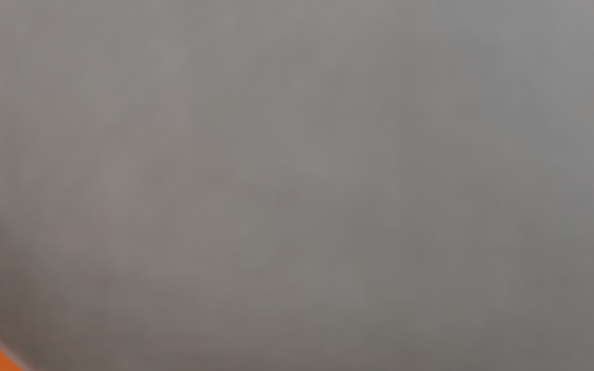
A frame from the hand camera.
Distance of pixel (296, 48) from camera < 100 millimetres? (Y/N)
Y.
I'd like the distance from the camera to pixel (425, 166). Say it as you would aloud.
Thirty-nine millimetres.
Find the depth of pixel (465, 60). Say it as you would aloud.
Thirty-seven millimetres.
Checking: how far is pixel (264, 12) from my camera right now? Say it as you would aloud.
Thirty-nine millimetres.
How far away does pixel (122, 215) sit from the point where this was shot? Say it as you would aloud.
Forty-four millimetres.
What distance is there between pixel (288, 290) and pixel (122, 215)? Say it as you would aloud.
Eleven millimetres.
